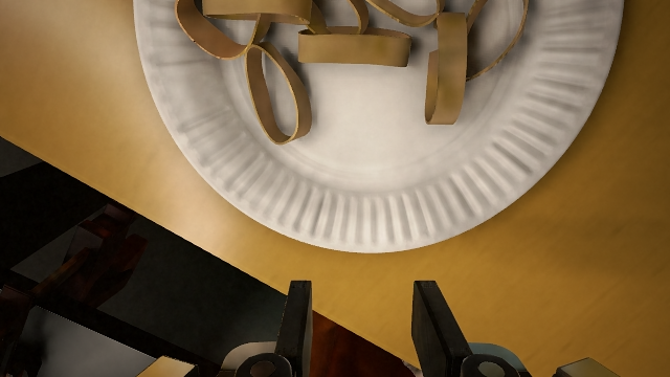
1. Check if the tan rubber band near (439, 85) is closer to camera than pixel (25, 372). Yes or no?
yes
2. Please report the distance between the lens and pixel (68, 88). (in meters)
0.201
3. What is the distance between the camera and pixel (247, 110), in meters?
0.203
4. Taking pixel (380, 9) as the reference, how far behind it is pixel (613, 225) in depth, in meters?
0.053
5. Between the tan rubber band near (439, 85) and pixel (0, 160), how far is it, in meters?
1.219
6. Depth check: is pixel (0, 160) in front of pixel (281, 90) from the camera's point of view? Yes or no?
no
